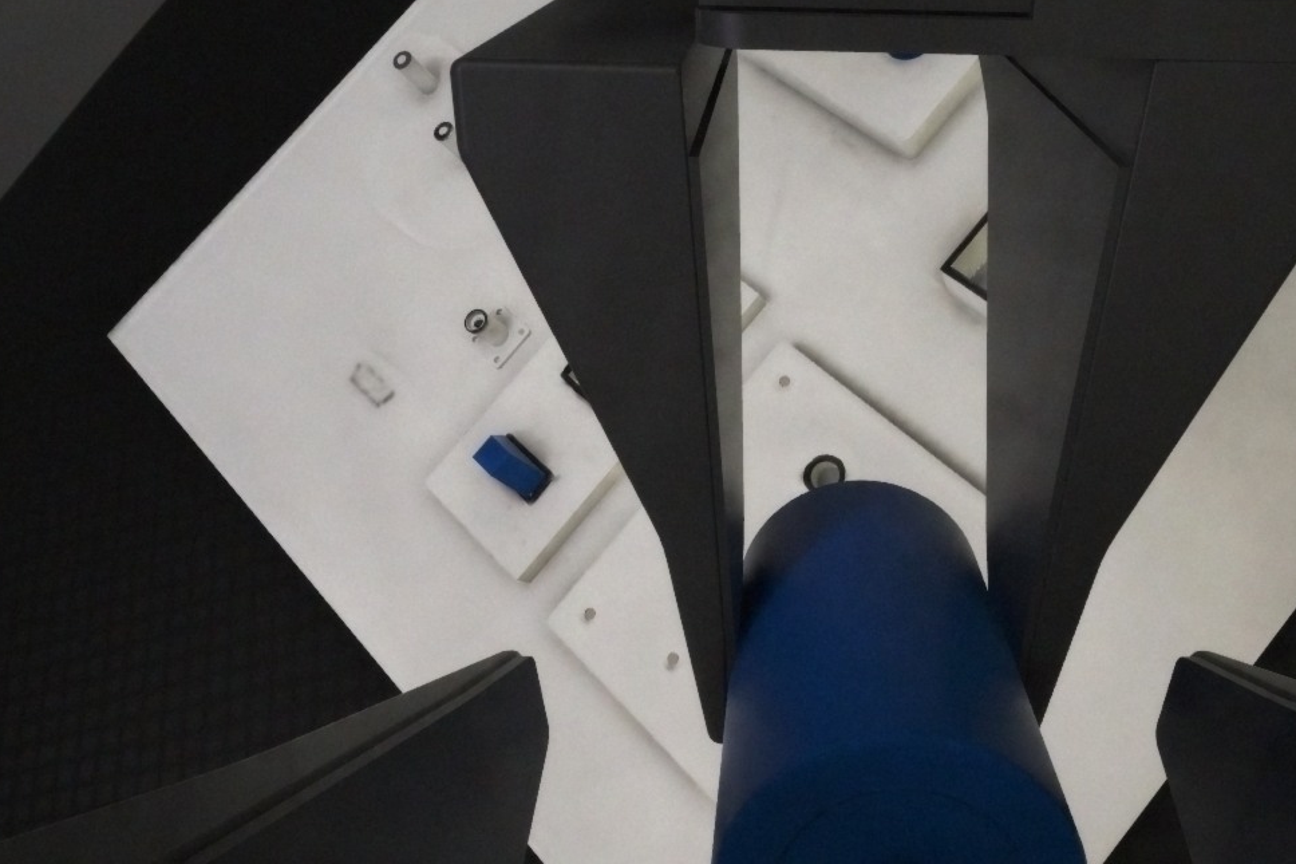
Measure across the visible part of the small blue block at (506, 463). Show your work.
Real size ≈ 2.2 cm
Edge pixels: (484, 442), (534, 491)
Size in pixels = sqrt((534 - 484)^2 + (491 - 442)^2) = 70 px
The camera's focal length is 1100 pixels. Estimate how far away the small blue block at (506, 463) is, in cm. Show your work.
Distance from the camera = focal length * real size / size in pixels = 1100 * 2.2 / 70 = 34.6 cm
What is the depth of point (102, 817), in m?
0.05
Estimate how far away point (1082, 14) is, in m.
0.10
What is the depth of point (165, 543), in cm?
39.5
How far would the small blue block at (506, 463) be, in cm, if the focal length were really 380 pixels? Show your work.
Distance from the camera = focal length * real size / size in pixels = 380 * 2.2 / 70 = 11.9 cm
